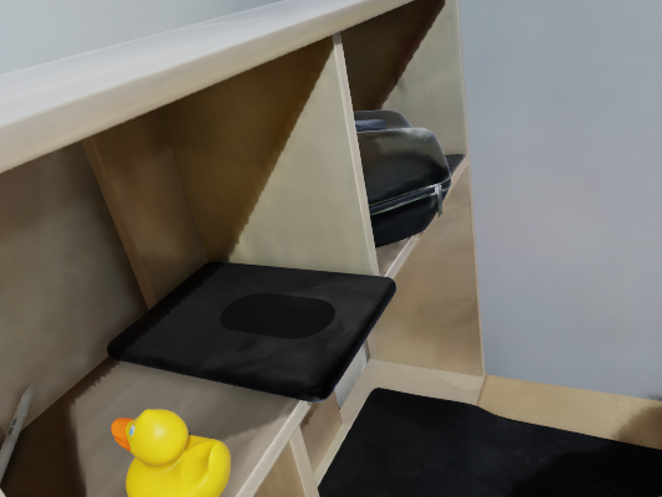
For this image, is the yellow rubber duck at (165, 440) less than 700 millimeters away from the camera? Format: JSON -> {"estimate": true}
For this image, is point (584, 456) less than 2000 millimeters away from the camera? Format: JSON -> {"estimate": true}
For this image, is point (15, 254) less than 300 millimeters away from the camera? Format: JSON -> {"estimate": false}
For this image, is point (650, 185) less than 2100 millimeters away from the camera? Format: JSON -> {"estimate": true}
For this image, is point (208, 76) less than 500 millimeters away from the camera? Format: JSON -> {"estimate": true}
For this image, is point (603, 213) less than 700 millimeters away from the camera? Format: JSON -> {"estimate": false}
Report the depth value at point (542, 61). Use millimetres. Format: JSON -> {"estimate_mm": 1105}
